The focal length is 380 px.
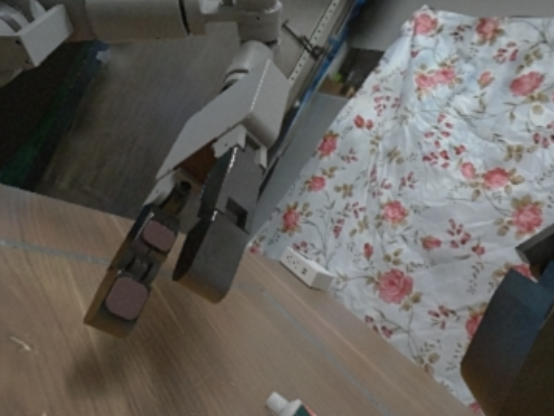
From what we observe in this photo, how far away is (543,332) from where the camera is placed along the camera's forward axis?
0.372ft

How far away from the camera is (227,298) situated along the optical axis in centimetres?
63.2

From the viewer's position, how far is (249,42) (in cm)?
54.0

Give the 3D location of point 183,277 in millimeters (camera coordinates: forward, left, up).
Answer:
(245, 57, -43)

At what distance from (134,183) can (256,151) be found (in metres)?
1.776

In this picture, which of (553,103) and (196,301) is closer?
(196,301)

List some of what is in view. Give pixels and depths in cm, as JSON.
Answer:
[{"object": "white box", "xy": [300, 267], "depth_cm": 96.5}]

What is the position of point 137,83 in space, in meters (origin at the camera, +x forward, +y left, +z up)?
(1.816, 0.642, 0.586)

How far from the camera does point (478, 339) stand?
0.145 m

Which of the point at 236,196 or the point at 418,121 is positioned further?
the point at 418,121

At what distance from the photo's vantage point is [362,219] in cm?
100.1

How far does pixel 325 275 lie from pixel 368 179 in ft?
0.980

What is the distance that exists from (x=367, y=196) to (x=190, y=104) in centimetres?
129.5

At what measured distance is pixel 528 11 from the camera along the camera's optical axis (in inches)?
58.92

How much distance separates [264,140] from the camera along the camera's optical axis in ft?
1.196

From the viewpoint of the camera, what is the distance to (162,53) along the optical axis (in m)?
1.822

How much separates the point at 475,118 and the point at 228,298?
2.306 feet
